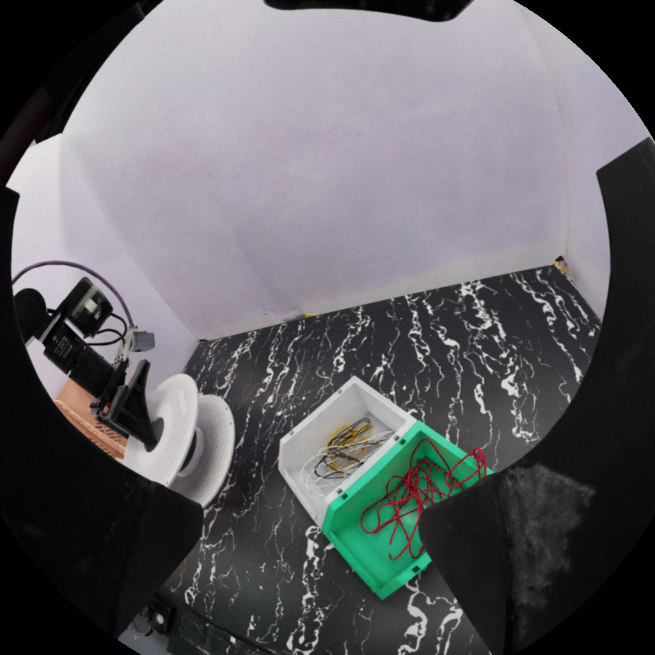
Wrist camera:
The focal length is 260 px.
Along the viewing direction, how far away is the red cables located at (x=483, y=455)?
A: 0.129 m B: 0.422 m C: 0.284 m D: 0.191 m
D
If I'm looking through this camera, how far away is the red cable located at (x=421, y=549)?
A: 0.029 m B: 0.208 m C: 0.109 m D: 0.057 m
B
Camera-to-point (x=113, y=391) range?
A: 0.916 m B: 0.263 m C: 0.491 m D: 0.141 m
B
For this image, determine the depth of point (x=120, y=368).
A: 0.544 m B: 0.072 m C: 0.277 m D: 0.142 m
C
